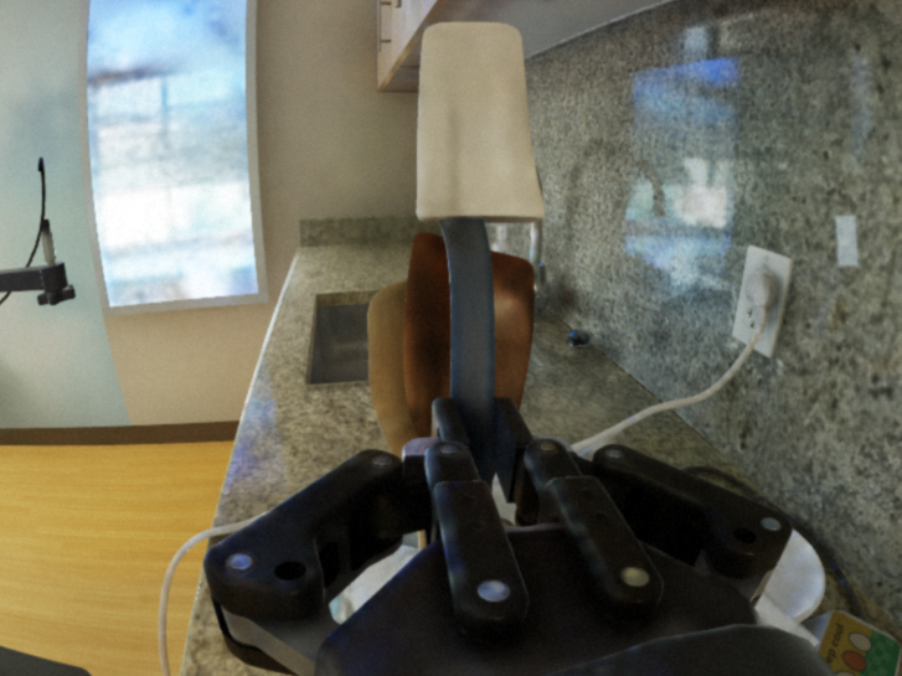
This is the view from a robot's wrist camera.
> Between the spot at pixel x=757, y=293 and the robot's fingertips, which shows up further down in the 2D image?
the robot's fingertips
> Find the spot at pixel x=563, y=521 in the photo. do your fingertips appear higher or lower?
higher
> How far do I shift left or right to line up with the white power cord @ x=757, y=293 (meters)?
0.354 m right
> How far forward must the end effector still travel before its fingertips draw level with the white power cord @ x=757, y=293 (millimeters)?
roughly 243 mm
